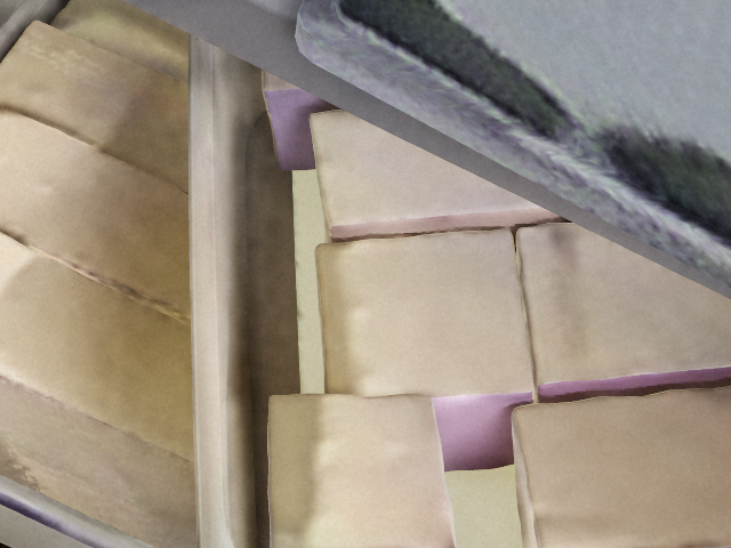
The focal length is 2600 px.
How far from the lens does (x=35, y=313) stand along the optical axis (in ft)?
4.47

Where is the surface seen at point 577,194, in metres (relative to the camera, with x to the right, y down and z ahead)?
(0.081, -0.030, 0.992)

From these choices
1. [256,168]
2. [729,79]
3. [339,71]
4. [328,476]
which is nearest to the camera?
[729,79]

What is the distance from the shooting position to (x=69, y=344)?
4.441 ft

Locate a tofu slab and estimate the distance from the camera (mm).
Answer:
[80,93], 1462 mm

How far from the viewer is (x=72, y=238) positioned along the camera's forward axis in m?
1.40

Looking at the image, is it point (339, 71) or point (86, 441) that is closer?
point (339, 71)

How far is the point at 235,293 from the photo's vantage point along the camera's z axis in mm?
1345

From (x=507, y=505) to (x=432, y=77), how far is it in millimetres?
353

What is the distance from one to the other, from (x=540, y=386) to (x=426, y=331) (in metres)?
0.06

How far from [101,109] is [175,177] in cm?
6.4

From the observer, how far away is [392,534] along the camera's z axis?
1.17 meters

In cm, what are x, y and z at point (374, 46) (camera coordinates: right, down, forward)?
(0.3, -8.9, 101.4)

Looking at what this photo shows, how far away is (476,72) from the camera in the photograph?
0.99 meters

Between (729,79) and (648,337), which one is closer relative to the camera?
(729,79)

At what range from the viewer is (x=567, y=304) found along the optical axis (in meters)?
1.25

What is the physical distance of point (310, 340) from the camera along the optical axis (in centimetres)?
135.3

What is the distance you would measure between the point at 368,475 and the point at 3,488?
0.704 feet
